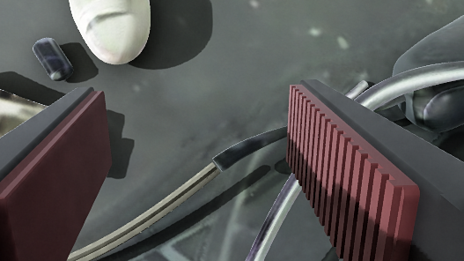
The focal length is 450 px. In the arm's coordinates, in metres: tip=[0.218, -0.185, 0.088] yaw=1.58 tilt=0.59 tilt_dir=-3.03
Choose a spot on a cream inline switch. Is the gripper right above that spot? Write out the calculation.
Cream inline switch: at (107, 13)
Where the gripper would land: (211, 178)
Gap right in the picture ≈ -0.042 m
Gap up in the picture ≈ 0.072 m
Picture right, in the arm's axes = (cos(yaw), sin(yaw)) = (cos(1.58), sin(1.58)) = (-0.009, 1.000)
Picture up, in the arm's axes = (-sin(yaw), cos(yaw)) = (-1.000, -0.009)
Move = gap right × picture right + gap up × picture up = -0.042 × (-0.009, 1.000) + 0.072 × (-1.000, -0.009) = (-0.072, -0.043) m
Target = tip + move = (0.218, -0.185) + (-0.072, -0.043) = (0.146, -0.228) m
Length of the move = √((-0.072)² + (-0.043)²) = 0.084 m
Lined up (within 0.02 m)? 0.084 ≥ 0.02, so no
